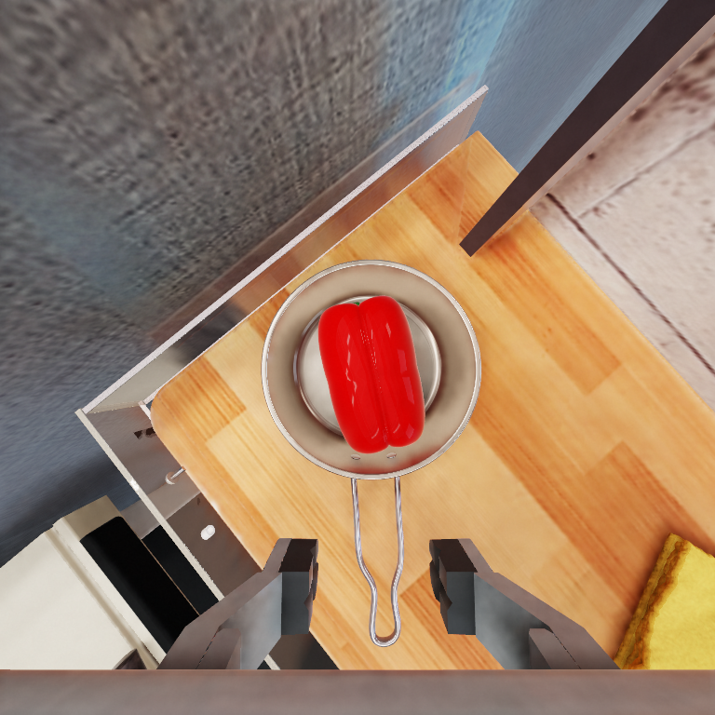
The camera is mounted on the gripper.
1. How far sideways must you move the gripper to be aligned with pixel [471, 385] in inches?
Something like 1.8 inches right.
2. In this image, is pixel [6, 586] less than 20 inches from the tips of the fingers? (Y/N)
Y.
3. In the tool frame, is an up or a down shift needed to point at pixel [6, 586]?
Move the gripper down.
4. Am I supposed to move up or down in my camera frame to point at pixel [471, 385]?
Up, as the camera sees it.
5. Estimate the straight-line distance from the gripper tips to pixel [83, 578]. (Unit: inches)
Pixel [83, 578] is 8.8 inches away.
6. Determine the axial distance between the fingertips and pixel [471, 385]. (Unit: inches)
Pixel [471, 385]: 0.6 inches.
